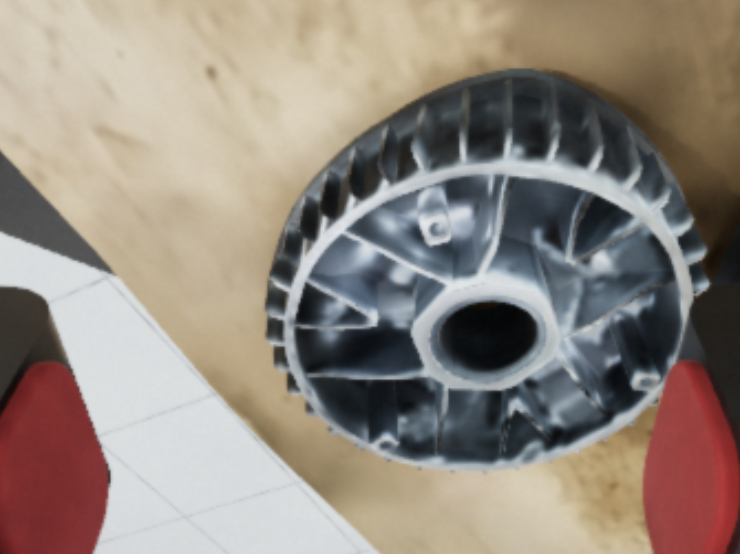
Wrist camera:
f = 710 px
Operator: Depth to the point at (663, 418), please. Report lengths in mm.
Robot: 109 millimeters
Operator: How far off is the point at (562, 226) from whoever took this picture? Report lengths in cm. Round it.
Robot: 16 centimeters
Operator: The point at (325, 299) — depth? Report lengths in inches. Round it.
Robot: 7 inches
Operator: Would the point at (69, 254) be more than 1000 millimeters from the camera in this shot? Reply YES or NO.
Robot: NO
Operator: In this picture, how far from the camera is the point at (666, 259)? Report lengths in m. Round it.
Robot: 0.15 meters
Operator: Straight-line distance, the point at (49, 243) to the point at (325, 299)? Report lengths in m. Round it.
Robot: 0.74 meters
